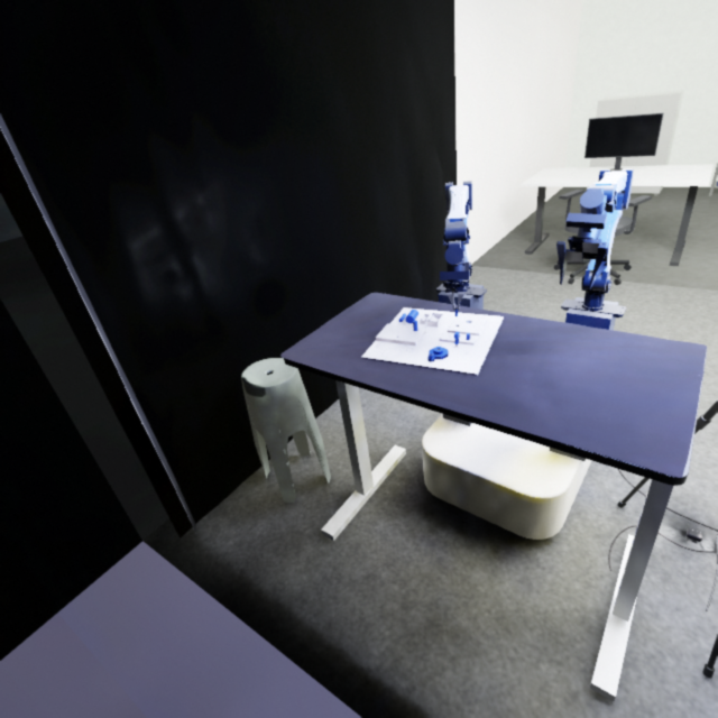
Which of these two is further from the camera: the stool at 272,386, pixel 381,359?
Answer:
The stool at 272,386.
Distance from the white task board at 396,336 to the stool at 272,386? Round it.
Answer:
0.7 m.
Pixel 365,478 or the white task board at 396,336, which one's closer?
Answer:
The white task board at 396,336.
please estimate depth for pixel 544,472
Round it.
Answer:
1.8 m.
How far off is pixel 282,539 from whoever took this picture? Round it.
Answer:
2.1 m.
